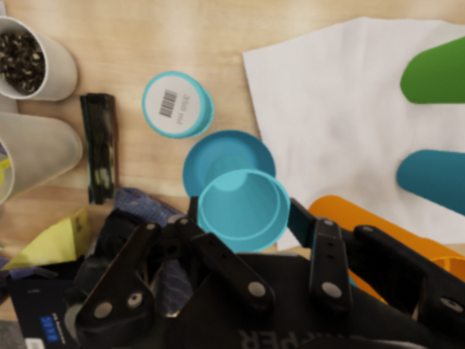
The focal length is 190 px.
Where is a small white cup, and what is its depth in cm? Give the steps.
Location: (1, 64)
Endpoints: (5, 95), (40, 33)
Apparent size = √((40 − 5)² + (95 − 33)²) = 71 px
Real size ≈ 8.2 cm
Depth = focal length × real size / apparent size = 190 × 8.2 / 71 = 21.9 cm
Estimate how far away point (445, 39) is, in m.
0.237
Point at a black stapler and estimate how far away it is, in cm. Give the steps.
Location: (104, 175)
Endpoints: (98, 93), (105, 201)
Apparent size = √((105 − 98)² + (201 − 93)²) = 108 px
Real size ≈ 15.1 cm
Depth = focal length × real size / apparent size = 190 × 15.1 / 108 = 26.6 cm
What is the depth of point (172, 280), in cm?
31.2
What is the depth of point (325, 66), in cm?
24.4
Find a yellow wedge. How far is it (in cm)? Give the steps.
Location: (60, 239)
Endpoints: (40, 234), (58, 262)
Apparent size = √((58 − 40)² + (262 − 234)²) = 33 px
Real size ≈ 5.2 cm
Depth = focal length × real size / apparent size = 190 × 5.2 / 33 = 29.9 cm
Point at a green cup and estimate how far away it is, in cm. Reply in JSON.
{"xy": [457, 76], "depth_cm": 19.0}
